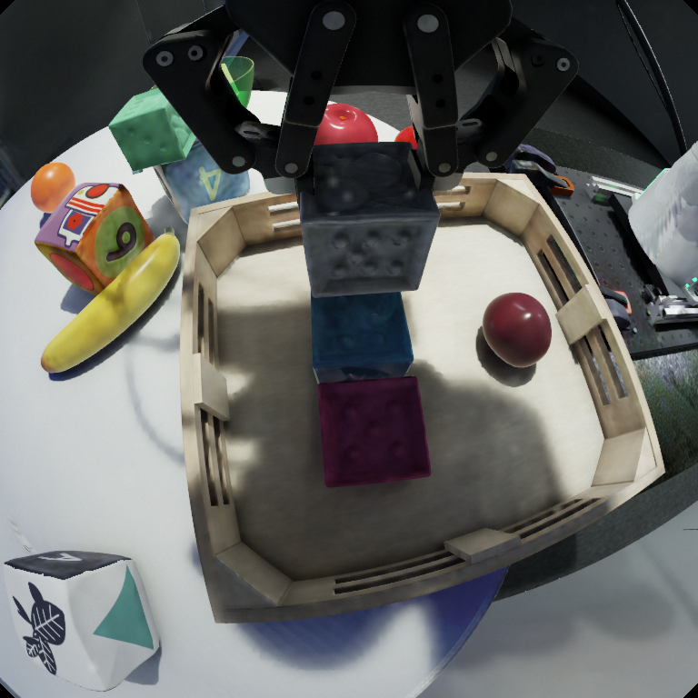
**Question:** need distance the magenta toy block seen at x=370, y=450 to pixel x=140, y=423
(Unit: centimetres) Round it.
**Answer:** 18

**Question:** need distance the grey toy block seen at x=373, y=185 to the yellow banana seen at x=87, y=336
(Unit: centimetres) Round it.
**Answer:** 24

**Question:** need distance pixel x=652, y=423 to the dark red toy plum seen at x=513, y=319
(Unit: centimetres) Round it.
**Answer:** 13

